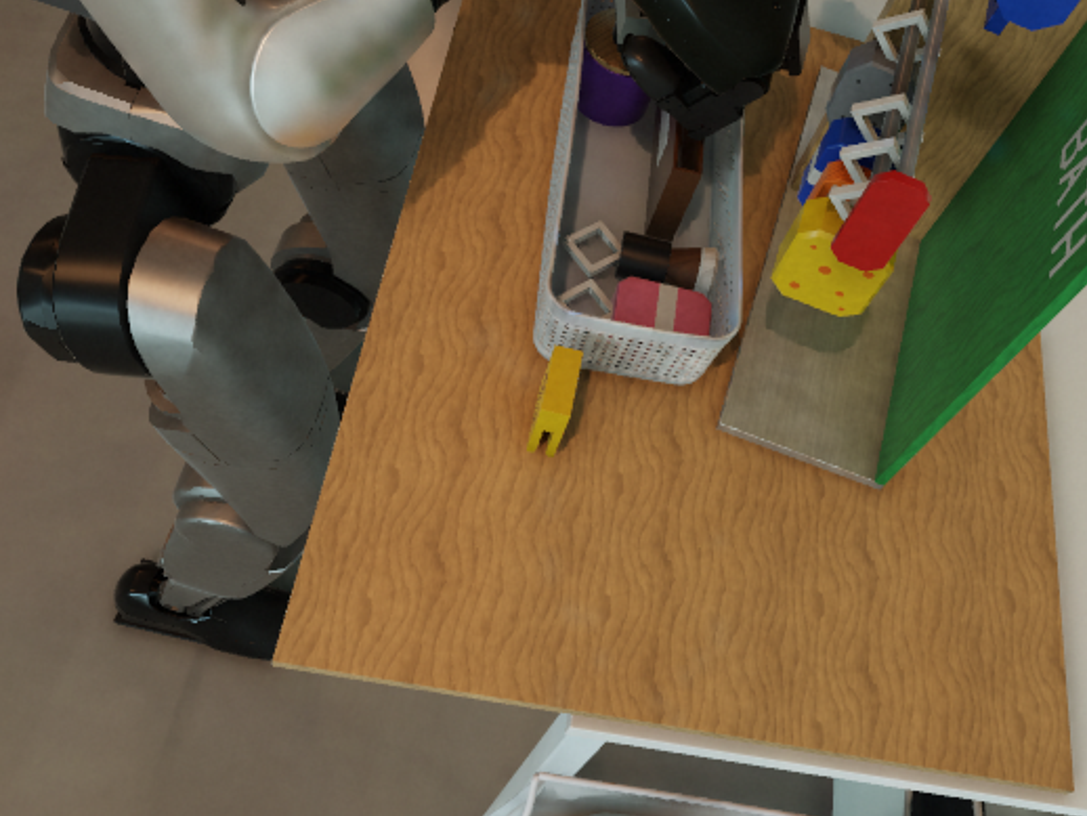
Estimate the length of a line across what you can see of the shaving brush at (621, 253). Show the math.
True span: about 8.4 cm
Opposite edges: (562, 242), (717, 272)
Span in pixels = sqrt((717 - 562)^2 + (272 - 242)^2) = 158 px
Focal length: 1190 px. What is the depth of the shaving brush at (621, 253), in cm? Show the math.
Depth = focal length * true span / span in pixels = 1190 * 8.4 / 158 = 63.3 cm
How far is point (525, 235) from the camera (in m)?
0.65
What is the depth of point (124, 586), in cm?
117.2
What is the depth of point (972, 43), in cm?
59.7
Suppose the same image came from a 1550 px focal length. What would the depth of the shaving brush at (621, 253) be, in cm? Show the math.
Depth = focal length * true span / span in pixels = 1550 * 8.4 / 158 = 82.4 cm
